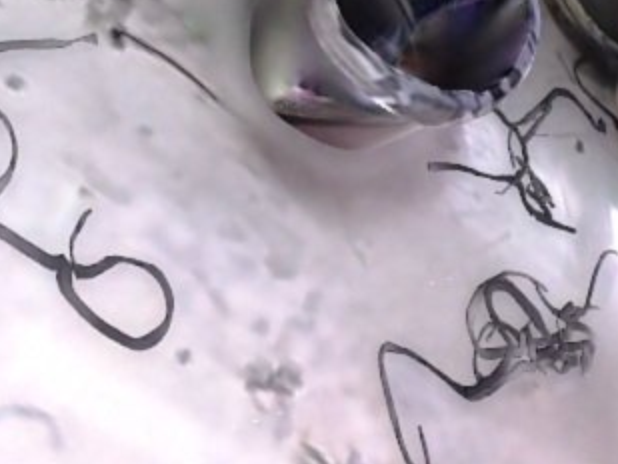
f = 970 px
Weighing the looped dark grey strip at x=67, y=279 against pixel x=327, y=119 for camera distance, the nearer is the looped dark grey strip at x=67, y=279.
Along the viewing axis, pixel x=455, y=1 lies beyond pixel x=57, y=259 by 5.0 inches.
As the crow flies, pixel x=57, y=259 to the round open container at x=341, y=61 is 5.4 inches.
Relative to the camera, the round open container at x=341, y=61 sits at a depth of 15.7 inches.
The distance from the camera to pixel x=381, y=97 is 16.0 inches.
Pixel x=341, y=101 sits 16.9 inches from the camera.
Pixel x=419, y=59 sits 20.1 inches from the camera.
